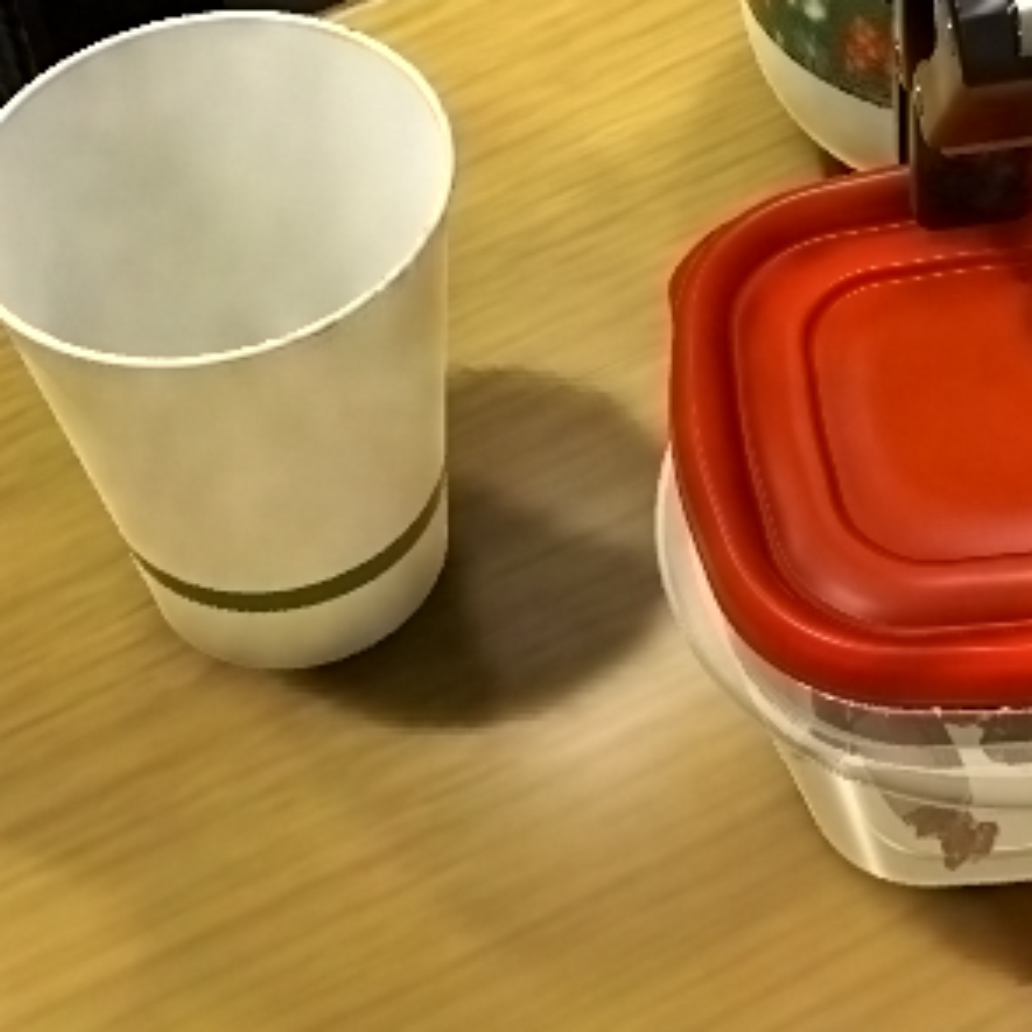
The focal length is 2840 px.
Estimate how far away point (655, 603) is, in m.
0.571
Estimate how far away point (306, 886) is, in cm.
52.7
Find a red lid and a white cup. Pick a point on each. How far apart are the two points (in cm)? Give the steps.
Red lid: pixel (918, 393), depth ≈ 48.8 cm
White cup: pixel (306, 166), depth ≈ 55.3 cm
Gap in the image plane ≈ 12.5 cm
Depth gap = 55.3 - 48.8 = 6.5 cm
Straight-line distance = √(gap in the image plane² + depth gap²) = √(12.5² + 6.5²) = 14.1 cm
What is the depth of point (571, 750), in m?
0.547
